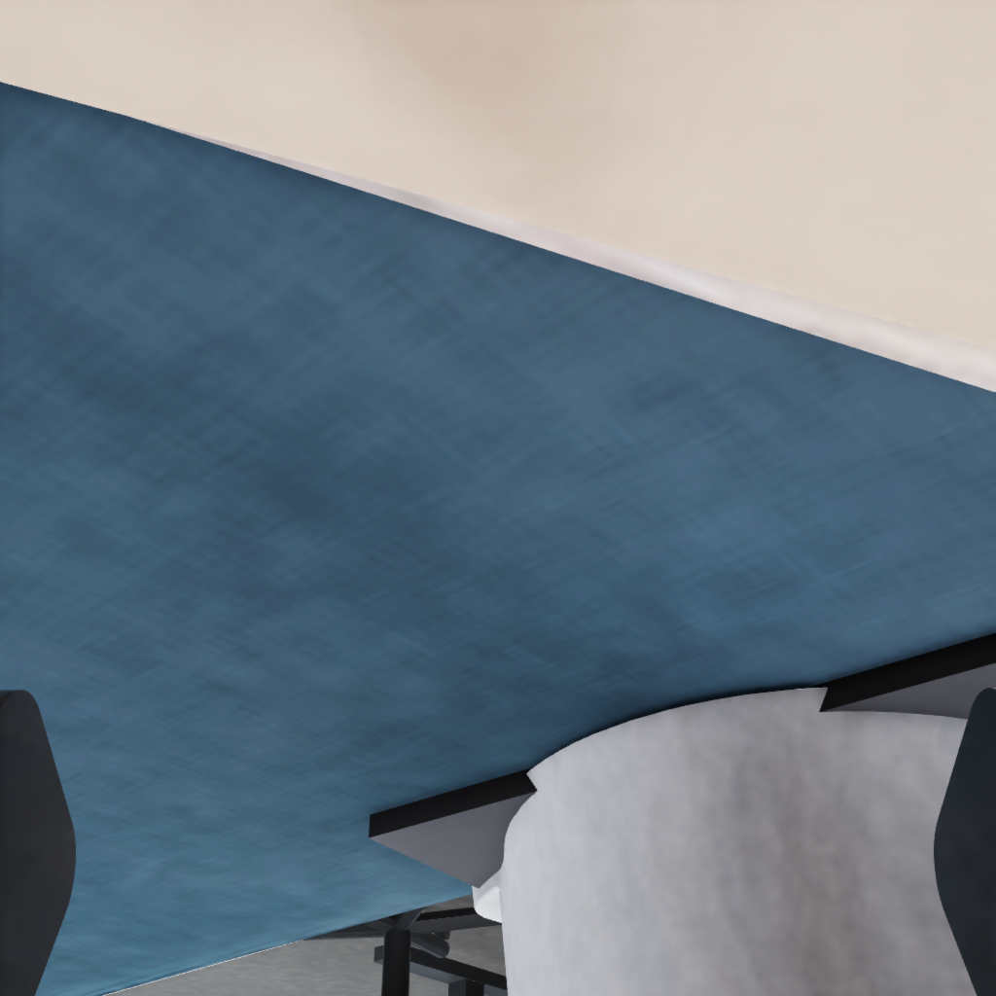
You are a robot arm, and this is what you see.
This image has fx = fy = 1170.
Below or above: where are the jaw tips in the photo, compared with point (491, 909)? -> Above
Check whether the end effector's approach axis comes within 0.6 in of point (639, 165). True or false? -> False
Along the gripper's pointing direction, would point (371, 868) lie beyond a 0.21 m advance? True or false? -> False
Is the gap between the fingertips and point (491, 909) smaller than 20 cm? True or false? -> False
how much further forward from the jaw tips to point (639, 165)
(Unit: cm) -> About 6.3 cm
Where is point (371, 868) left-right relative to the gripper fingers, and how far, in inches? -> 1.4 in to the left
